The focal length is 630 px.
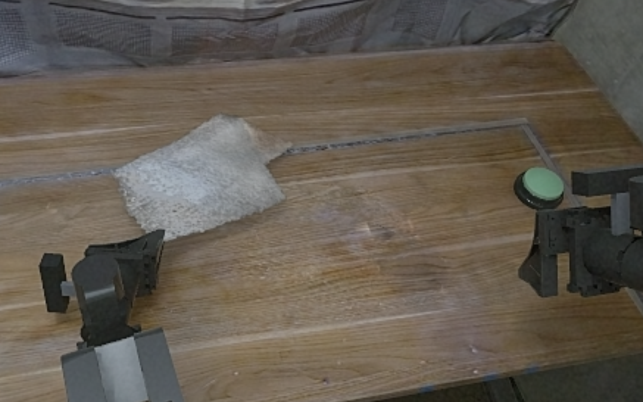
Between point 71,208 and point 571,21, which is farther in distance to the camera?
point 571,21

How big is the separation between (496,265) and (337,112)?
420 millimetres

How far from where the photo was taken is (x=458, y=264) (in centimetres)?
108.3

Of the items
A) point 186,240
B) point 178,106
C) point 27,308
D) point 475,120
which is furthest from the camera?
point 475,120

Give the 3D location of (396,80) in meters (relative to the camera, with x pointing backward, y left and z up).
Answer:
(-1.352, -0.158, 0.259)

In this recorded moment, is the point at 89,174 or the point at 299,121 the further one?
the point at 299,121

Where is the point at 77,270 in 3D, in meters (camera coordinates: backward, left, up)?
(-0.751, 0.299, -0.085)

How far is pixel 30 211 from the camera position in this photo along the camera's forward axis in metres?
1.006

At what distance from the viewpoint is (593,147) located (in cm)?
131.2

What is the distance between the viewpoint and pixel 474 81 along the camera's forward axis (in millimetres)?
1387

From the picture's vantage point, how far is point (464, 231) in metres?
1.127

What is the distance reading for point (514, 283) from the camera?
1077 mm

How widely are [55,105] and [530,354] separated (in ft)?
3.065

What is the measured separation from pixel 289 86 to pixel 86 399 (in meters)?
0.886

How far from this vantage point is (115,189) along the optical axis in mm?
1062

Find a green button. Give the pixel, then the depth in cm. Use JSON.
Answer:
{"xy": [542, 186], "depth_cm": 116.8}

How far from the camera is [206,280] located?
98.4 cm

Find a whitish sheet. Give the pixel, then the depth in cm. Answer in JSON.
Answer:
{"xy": [194, 168], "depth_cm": 104.3}

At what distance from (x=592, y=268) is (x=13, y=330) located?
763 mm
